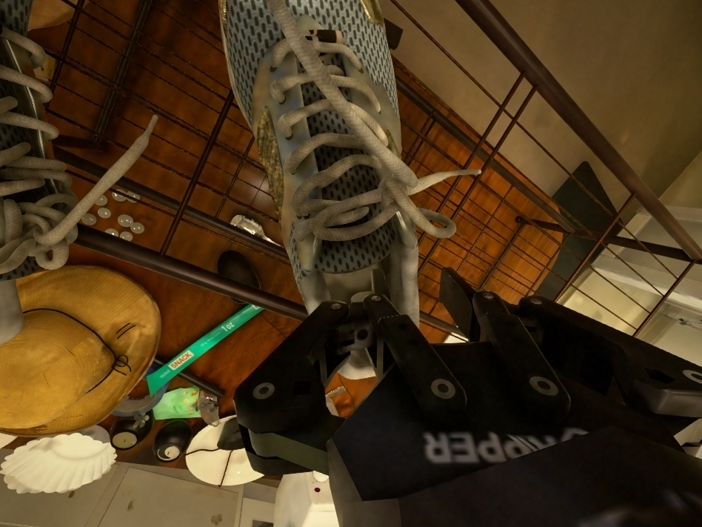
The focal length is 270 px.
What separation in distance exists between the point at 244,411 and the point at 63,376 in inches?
20.91

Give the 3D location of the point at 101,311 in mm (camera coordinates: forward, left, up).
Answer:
(458, 414, -79)

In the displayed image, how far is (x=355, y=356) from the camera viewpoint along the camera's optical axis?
0.171 metres

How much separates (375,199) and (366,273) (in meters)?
0.110

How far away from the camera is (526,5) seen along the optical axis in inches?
47.58

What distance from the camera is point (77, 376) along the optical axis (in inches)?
16.46

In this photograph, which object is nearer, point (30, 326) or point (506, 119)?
point (30, 326)

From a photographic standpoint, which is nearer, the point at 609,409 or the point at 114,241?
the point at 609,409

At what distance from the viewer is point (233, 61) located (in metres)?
0.142

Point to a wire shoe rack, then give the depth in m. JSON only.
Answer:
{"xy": [573, 112], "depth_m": 0.235}

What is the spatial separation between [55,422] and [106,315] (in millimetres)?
226

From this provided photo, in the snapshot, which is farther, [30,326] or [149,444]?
[149,444]

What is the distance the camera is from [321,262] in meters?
0.120

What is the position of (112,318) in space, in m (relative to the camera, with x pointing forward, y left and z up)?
(0.466, 0.402, -0.092)

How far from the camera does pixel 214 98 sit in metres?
0.434

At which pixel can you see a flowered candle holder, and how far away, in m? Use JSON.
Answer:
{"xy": [124, 426], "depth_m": 0.536}

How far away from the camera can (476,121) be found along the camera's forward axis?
4.393 ft

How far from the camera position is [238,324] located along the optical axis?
55.0cm

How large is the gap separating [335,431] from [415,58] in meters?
1.509

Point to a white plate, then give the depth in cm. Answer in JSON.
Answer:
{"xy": [213, 470], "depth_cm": 66.5}
